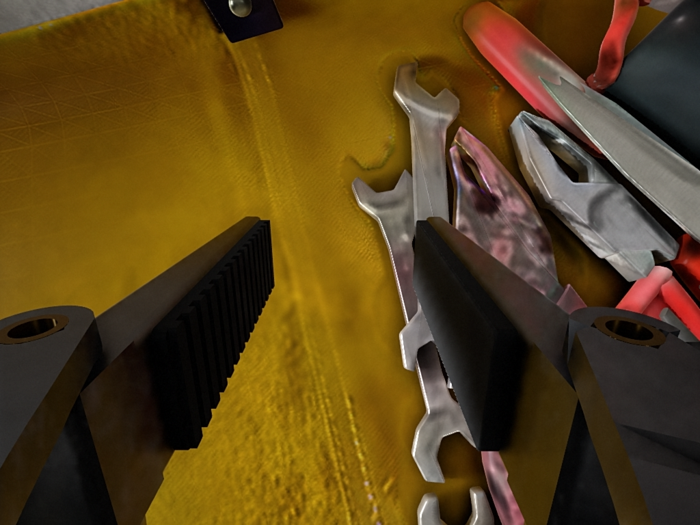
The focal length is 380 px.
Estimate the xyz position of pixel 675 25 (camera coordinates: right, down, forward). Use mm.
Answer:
(118, -86, 137)

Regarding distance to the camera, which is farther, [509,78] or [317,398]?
[509,78]

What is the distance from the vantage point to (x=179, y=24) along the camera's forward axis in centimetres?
15.9

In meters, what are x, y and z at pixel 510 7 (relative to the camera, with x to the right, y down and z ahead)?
(0.078, -0.124, 0.185)

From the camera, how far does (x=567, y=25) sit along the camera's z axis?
0.630ft

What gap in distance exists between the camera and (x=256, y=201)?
0.171 meters

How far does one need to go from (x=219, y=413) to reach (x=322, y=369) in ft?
0.143

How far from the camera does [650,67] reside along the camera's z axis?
0.472 ft

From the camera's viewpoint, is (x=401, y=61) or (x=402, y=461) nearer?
(x=402, y=461)

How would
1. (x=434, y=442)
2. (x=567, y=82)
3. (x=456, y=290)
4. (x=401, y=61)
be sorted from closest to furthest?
1. (x=456, y=290)
2. (x=434, y=442)
3. (x=567, y=82)
4. (x=401, y=61)

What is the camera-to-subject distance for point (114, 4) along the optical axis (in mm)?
146

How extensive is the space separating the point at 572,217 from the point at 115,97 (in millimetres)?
212

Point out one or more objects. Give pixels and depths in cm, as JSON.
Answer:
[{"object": "open end wrench", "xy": [401, 235], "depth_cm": 16.0}, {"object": "red-handled cutter", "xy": [626, 240], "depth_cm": 15.0}]

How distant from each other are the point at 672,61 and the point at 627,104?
0.021m

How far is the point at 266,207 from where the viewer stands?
17.1 centimetres

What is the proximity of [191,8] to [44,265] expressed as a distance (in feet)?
0.408

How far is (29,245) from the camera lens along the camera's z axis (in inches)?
6.50

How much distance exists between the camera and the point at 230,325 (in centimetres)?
7.3
